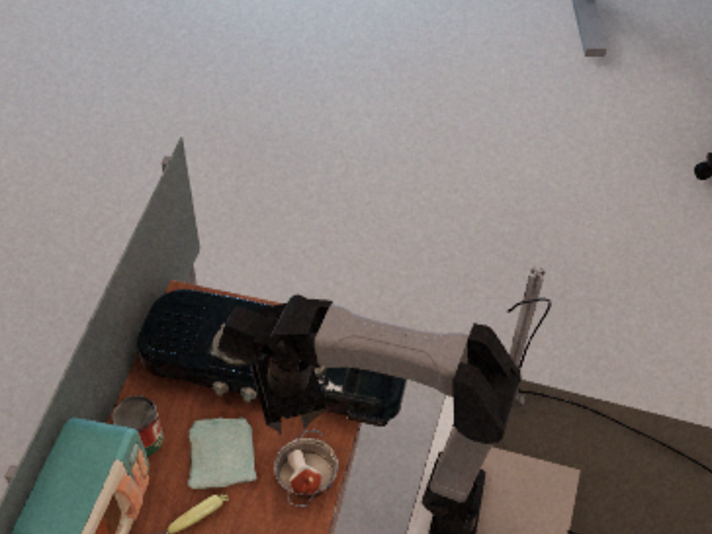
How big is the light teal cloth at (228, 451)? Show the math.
Actual size ≈ 10.1 cm
Edge pixels: (189, 455), (254, 449)
Size in pixels = √((254 − 189)² + (455 − 449)²) = 65 px
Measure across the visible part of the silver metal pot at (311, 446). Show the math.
Actual size ≈ 9.8 cm
Edge pixels: (281, 486), (332, 448)
Size in pixels = √((332 − 281)² + (486 − 448)²) = 64 px
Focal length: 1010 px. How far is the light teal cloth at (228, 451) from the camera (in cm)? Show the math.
Depth = focal length × actual size / size in pixels = 1010 × 10.1 / 65 = 156.9 cm
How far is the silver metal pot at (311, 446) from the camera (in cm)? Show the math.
Depth = focal length × actual size / size in pixels = 1010 × 9.8 / 64 = 154.7 cm
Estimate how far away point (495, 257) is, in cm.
282.1
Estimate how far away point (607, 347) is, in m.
2.668
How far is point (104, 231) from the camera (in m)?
2.777
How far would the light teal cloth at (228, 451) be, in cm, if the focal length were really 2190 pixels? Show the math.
Depth = focal length × actual size / size in pixels = 2190 × 10.1 / 65 = 340.3 cm
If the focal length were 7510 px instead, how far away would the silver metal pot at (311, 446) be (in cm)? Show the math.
Depth = focal length × actual size / size in pixels = 7510 × 9.8 / 64 = 1150.0 cm
